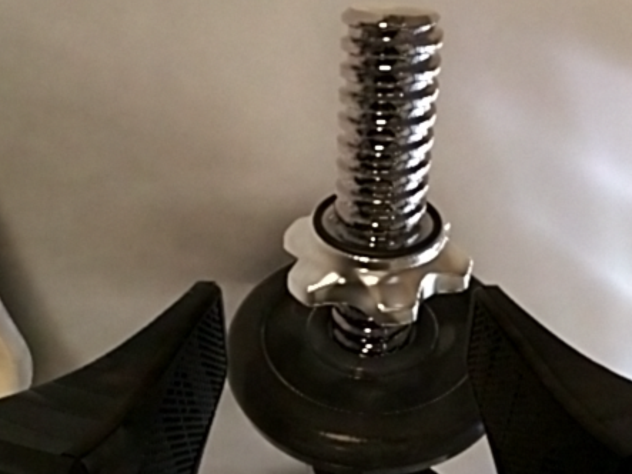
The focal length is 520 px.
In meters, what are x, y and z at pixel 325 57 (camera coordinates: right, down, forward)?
(0.003, -0.057, 0.160)

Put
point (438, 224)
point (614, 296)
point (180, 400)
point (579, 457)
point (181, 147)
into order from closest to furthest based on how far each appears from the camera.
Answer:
point (579, 457), point (180, 400), point (438, 224), point (181, 147), point (614, 296)

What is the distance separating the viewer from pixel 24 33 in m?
0.124

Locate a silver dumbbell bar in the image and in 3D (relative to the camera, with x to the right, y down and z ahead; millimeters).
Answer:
(371,72), at (12, -35, 109)

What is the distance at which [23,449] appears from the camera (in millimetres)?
51

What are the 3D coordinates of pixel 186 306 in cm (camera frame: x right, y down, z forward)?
(-2.6, 1.5, 10.5)

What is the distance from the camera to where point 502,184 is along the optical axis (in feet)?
0.719

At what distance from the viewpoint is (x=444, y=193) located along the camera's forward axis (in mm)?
209

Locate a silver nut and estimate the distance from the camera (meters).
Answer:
[320, 251], 0.136 meters

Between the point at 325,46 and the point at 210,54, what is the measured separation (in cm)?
3.7

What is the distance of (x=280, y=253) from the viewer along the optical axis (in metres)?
0.195

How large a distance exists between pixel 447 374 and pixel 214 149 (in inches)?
3.88

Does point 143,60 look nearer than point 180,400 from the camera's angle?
No

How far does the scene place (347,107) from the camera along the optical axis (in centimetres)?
12.0

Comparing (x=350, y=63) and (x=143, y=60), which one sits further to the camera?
(x=143, y=60)

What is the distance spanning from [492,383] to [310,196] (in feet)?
0.335

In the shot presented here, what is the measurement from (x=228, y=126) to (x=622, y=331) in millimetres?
348

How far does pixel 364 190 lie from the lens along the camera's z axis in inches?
4.98

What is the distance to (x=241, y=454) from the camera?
0.836ft
